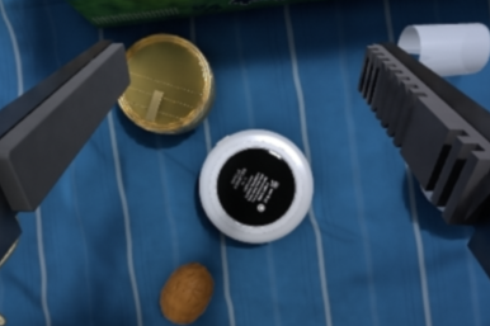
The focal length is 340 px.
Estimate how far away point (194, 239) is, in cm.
25.3
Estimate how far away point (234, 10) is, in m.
0.248
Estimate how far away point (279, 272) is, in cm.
24.9
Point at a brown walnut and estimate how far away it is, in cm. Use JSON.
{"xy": [193, 296], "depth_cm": 22.3}
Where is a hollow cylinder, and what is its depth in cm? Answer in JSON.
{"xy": [455, 42], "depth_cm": 20.8}
